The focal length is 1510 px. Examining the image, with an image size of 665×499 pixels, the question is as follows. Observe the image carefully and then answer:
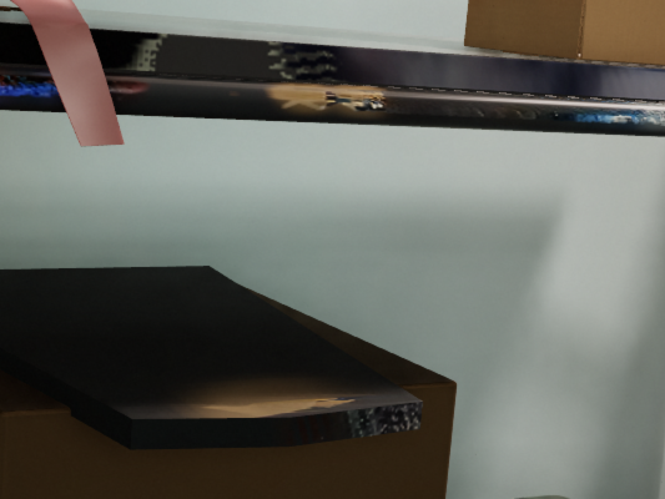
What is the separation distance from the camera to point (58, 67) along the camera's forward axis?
516 mm

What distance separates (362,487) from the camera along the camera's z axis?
68.3cm

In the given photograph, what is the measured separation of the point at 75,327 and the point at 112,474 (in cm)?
10.5

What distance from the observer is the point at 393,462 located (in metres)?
0.69

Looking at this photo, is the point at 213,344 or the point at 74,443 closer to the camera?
the point at 74,443

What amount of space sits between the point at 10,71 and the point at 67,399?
14.7 centimetres

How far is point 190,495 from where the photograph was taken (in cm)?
63.9

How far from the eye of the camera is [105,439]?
0.61 meters

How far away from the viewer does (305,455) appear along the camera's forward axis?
0.66 meters

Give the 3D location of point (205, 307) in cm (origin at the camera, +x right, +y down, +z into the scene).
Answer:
(-6.5, 3.0, 76.9)

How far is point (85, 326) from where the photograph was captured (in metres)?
0.71

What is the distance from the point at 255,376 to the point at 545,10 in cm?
21.2

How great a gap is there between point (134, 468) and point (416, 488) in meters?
0.14

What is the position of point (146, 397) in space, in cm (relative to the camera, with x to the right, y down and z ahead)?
(-7.4, 5.8, 59.6)

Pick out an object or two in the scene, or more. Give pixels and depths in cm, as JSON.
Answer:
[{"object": "black flat slab", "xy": [116, 323], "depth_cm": 71.6}]

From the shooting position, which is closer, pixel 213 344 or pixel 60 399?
pixel 60 399

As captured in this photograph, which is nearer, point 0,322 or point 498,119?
point 498,119

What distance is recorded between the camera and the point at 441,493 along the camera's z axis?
2.320 feet
